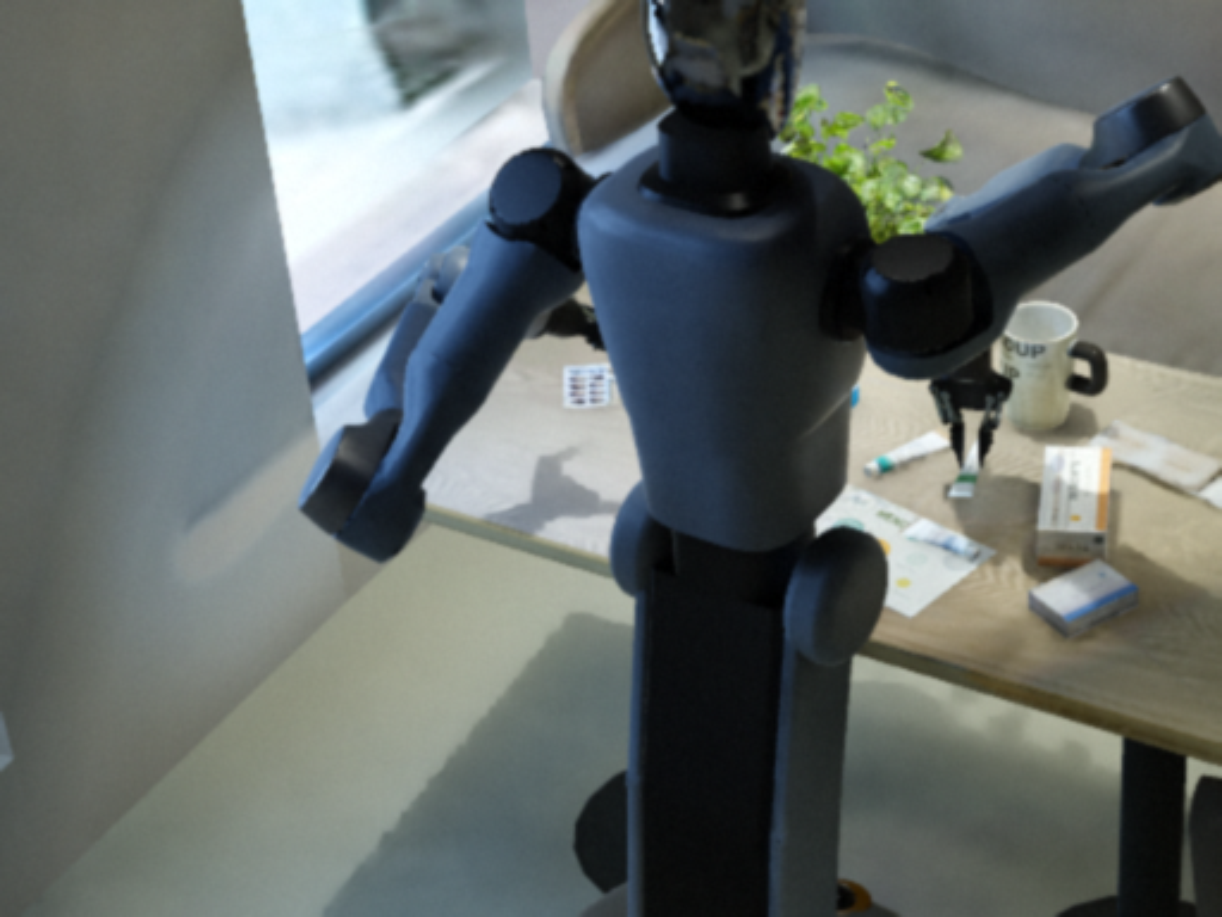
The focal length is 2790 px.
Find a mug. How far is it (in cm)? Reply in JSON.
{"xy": [1029, 340], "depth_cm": 333.4}
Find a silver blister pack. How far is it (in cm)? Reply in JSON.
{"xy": [583, 388], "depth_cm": 346.6}
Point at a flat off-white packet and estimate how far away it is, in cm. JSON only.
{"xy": [1137, 442], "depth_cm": 326.5}
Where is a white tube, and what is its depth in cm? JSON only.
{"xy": [939, 536], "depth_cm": 313.8}
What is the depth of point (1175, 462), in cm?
322.8
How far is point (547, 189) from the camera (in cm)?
274.8
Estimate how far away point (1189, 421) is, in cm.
330.6
